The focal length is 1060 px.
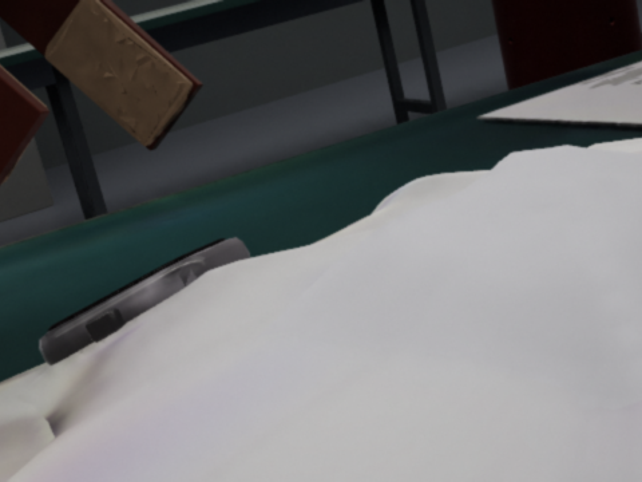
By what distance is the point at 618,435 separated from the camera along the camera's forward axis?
125mm

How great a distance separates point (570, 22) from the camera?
0.740 meters

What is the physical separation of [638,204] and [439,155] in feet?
0.927

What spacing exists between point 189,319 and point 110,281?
15.7 cm

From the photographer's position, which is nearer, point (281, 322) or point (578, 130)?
point (281, 322)

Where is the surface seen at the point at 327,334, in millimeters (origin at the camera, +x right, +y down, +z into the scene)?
(1, 15, 169)

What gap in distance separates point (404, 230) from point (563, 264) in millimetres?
32

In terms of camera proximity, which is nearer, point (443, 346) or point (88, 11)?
point (443, 346)

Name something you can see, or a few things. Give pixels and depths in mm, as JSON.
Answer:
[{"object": "white cloth", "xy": [488, 272], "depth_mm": 153}]

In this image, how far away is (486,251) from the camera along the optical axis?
15.7cm

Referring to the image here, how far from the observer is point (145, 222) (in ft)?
1.451

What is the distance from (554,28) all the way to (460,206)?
60.7 cm

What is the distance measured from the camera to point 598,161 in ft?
0.594

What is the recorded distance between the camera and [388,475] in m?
0.127

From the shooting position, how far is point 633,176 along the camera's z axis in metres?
0.171

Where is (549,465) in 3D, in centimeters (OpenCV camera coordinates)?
(2.6, 2.6, 12.4)

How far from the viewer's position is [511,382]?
0.458 ft

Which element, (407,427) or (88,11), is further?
(88,11)
